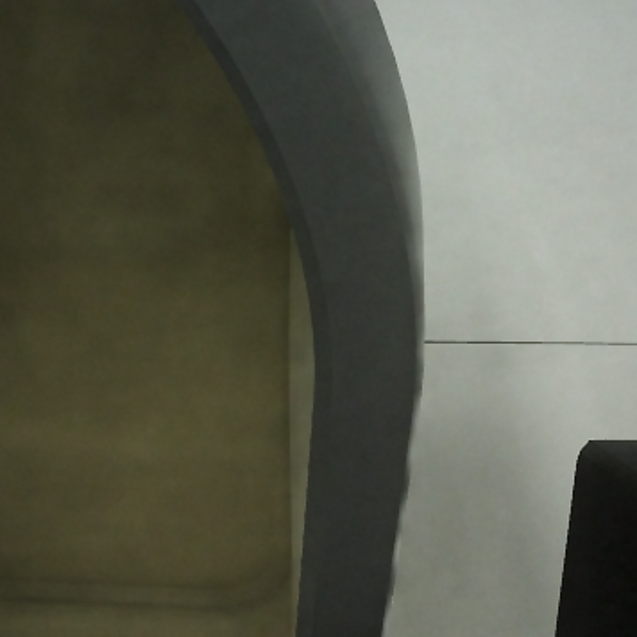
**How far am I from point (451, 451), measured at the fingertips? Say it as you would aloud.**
Three hundred seventy-five millimetres.

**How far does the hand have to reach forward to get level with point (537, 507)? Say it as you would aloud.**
Three hundred seven millimetres.

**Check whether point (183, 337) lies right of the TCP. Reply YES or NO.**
NO.

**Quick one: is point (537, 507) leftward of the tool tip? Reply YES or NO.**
NO.

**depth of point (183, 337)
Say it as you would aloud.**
Three hundred thirty-eight millimetres.

